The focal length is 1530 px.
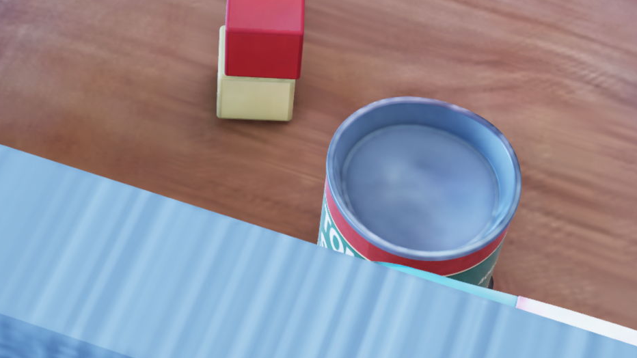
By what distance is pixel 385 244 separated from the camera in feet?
1.695

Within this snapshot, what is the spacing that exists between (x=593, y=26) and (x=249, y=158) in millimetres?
172

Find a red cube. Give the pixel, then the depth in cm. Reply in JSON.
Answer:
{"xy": [273, 25], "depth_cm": 59.8}

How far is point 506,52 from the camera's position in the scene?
2.214ft

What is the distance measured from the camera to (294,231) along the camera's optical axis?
0.613 metres

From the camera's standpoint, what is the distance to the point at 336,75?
66.1 cm

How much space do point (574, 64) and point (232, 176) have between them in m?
0.162

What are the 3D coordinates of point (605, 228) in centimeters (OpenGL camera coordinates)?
(11.7, -2.0, -62.4)

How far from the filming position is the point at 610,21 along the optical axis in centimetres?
68.9

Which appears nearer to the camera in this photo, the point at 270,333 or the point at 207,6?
the point at 270,333

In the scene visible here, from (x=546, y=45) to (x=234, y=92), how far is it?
5.79 inches

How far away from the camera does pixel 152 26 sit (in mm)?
670

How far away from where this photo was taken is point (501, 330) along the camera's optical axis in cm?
23.2

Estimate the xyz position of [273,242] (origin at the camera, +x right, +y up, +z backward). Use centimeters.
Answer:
(-0.7, -1.0, -23.9)

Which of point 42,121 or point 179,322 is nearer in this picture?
point 179,322

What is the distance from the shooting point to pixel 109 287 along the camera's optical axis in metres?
0.232

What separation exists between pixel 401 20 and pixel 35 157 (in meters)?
0.449

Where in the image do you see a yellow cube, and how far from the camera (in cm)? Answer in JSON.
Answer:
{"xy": [277, 105], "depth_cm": 63.4}
